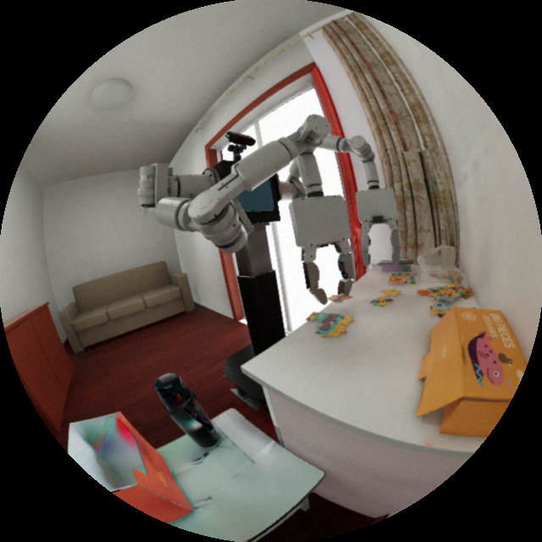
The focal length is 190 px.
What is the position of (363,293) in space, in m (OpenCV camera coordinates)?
(0.307, 0.074, 0.570)

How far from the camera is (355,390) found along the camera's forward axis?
0.215 m

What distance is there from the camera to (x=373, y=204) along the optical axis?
599 millimetres

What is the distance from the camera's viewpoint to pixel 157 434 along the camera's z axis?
65.9cm

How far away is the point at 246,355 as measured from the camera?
1082 mm

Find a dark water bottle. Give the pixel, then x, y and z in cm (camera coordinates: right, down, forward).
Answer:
(195, 425), at (-16.9, 34.4, 29.5)

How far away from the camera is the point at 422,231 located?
0.674m

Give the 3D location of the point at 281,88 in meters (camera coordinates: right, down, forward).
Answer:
(0.082, -1.410, 0.965)

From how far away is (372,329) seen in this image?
35.9 cm

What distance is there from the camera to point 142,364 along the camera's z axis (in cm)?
137.4

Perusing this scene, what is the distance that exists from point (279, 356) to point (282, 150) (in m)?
0.431

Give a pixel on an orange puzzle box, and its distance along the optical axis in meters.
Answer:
[461,349], 0.134 meters

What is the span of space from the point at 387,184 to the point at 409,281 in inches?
19.94

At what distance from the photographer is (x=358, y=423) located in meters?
0.160

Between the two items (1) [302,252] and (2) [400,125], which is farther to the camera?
(2) [400,125]

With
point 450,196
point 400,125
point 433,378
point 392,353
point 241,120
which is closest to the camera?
point 433,378

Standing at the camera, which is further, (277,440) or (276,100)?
(276,100)

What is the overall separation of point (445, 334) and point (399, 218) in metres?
0.718

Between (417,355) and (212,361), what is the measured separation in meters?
1.557
